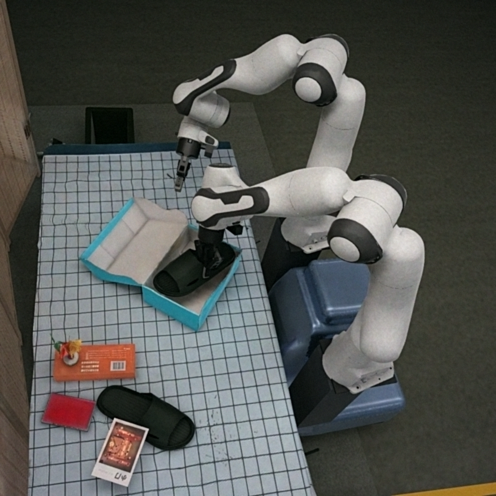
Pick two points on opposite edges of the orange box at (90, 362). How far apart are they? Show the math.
Actual size ~ 21.2 cm
Opposite edges: (54, 364), (135, 360)
Size in the image = sqrt((135 - 54)**2 + (364 - 360)**2) = 81 px
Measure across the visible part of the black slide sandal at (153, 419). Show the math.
Actual size ~ 27.1 cm
Opposite edges: (104, 388), (189, 442)
Size in the image = sqrt((189 - 104)**2 + (442 - 388)**2) = 101 px
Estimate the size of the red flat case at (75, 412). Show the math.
Actual size ~ 12.4 cm
Opposite edges: (45, 407), (92, 416)
Size in the image = sqrt((92 - 45)**2 + (416 - 407)**2) = 48 px
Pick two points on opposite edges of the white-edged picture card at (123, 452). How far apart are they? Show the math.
Actual size ~ 9.0 cm
Opposite edges: (103, 445), (137, 458)
Size in the image = sqrt((137 - 103)**2 + (458 - 445)**2) = 36 px
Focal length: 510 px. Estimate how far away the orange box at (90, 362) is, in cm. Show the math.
Distance = focal length * actual size / size in the image = 510 * 21.2 / 81 = 133.5 cm
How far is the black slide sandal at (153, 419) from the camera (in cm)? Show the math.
Distance = focal length * actual size / size in the image = 510 * 27.1 / 101 = 136.8 cm
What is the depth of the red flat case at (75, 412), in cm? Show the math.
Distance = focal length * actual size / size in the image = 510 * 12.4 / 48 = 131.8 cm
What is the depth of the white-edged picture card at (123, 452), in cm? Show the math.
Distance = focal length * actual size / size in the image = 510 * 9.0 / 36 = 127.5 cm
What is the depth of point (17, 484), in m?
1.481
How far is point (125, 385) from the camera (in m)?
1.417
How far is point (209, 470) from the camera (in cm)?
133.1
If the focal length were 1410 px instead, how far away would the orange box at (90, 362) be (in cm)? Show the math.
Distance = focal length * actual size / size in the image = 1410 * 21.2 / 81 = 369.0 cm
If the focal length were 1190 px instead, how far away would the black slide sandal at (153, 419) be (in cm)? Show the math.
Distance = focal length * actual size / size in the image = 1190 * 27.1 / 101 = 319.3 cm
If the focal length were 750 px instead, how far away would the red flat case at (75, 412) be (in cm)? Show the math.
Distance = focal length * actual size / size in the image = 750 * 12.4 / 48 = 193.8 cm
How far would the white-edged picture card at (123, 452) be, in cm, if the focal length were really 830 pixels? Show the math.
Distance = focal length * actual size / size in the image = 830 * 9.0 / 36 = 207.5 cm
